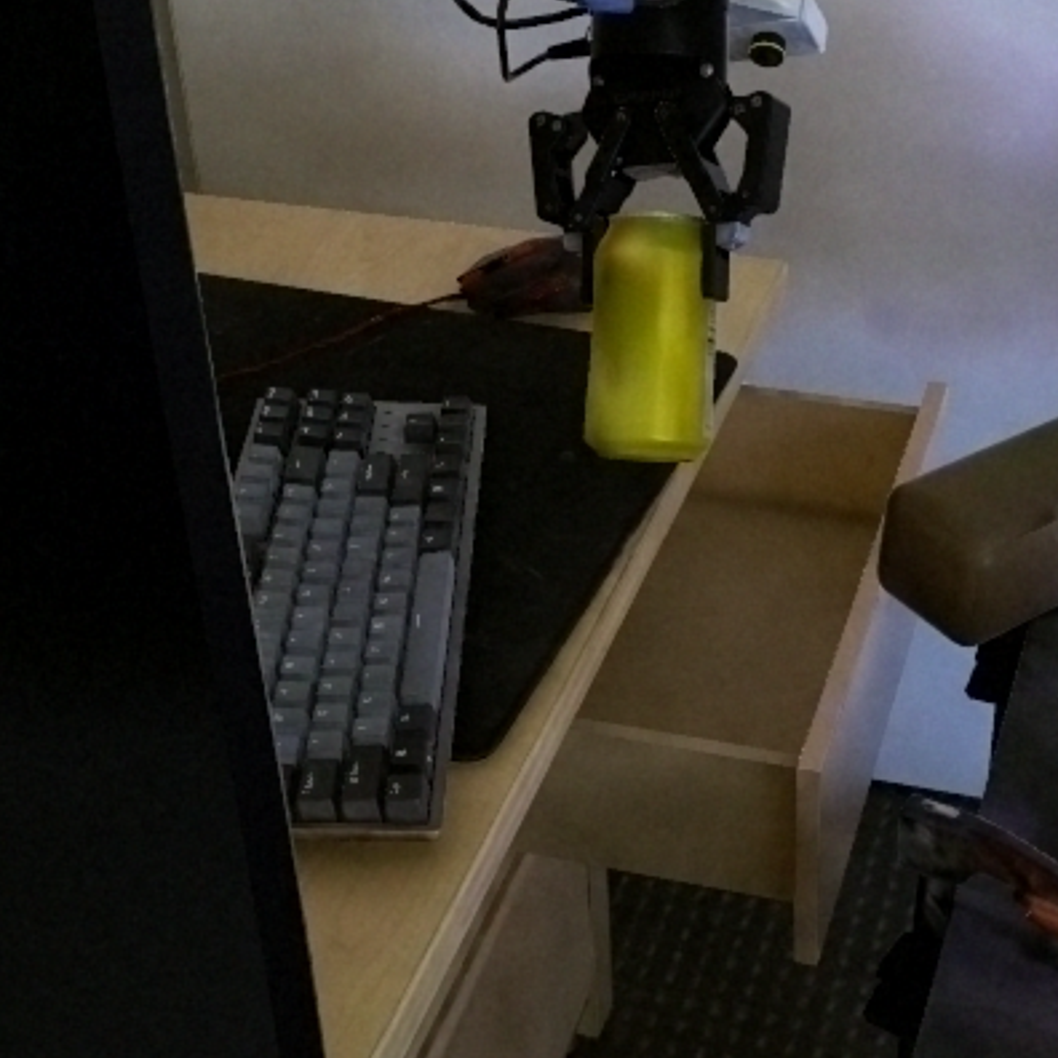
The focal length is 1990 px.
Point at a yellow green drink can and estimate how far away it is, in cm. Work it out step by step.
Position in the image: (666, 356)
Edges: (647, 461), (657, 211)
Size in the image = sqrt((657 - 647)**2 + (461 - 211)**2) = 250 px
Real size ~ 12.8 cm
Distance = focal length * real size / size in the image = 1990 * 12.8 / 250 = 101.9 cm
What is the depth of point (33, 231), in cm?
42.7
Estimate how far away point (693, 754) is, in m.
1.040
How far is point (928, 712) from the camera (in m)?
1.961
